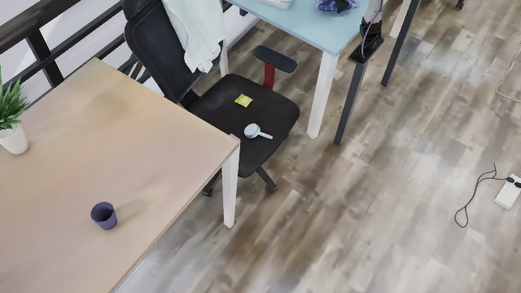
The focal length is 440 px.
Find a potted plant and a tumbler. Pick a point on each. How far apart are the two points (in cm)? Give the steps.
Potted plant: pixel (8, 110), depth ~ 150.5 cm
Tumbler: pixel (104, 211), depth ~ 152.8 cm
Difference across the image ~ 47.0 cm
Depth difference = 152.8 - 150.5 = 2.3 cm
Total distance = sqrt(difference across the image**2 + depth difference**2) = sqrt(47.0**2 + 2.3**2) = 47.1 cm
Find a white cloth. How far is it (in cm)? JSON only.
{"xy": [203, 22], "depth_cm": 201.6}
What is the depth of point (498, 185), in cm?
254.7
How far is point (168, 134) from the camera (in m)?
1.76
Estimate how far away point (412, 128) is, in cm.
276.5
